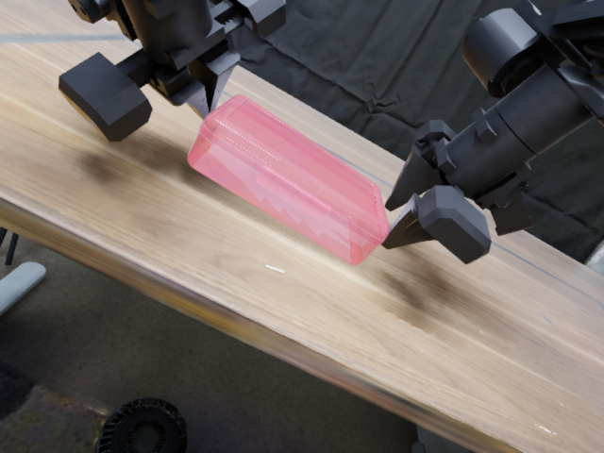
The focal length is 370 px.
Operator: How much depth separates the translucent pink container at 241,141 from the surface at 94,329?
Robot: The gap is 81.7 centimeters.
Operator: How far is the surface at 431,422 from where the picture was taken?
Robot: About 28.7 centimeters.
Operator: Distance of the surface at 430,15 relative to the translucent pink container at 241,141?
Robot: They're about 80.9 centimeters apart.
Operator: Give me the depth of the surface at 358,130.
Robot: Its depth is about 100.1 centimeters.
